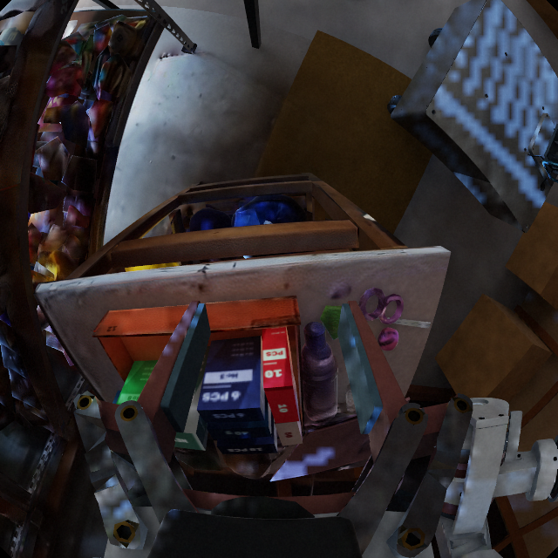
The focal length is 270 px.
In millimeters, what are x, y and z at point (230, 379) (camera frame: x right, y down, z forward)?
(-43, 89, 221)

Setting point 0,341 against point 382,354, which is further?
point 0,341

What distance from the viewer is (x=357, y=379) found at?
94 mm

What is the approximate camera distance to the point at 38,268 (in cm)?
60.9

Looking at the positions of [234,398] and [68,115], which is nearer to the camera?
[234,398]

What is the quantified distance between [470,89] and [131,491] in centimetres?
82.4

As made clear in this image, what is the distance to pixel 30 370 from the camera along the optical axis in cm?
36.5

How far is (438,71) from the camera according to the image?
0.436 m

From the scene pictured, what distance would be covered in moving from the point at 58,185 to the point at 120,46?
0.412 meters

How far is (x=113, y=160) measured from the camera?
1.736 ft

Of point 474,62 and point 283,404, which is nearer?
point 283,404

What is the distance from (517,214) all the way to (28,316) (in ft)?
4.153

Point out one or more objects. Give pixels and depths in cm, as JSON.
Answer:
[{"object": "red box", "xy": [278, 378], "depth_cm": 18.7}, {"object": "purple bottle", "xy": [323, 376], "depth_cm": 26.3}, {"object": "dark blue box", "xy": [234, 364], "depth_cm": 23.7}]

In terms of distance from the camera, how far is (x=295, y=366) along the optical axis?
0.294 meters

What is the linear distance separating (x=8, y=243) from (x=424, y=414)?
508 mm

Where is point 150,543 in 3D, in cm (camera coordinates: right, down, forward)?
(-3.0, 6.2, 3.5)

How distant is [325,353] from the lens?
258mm

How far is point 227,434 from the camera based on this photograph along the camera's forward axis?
204 millimetres
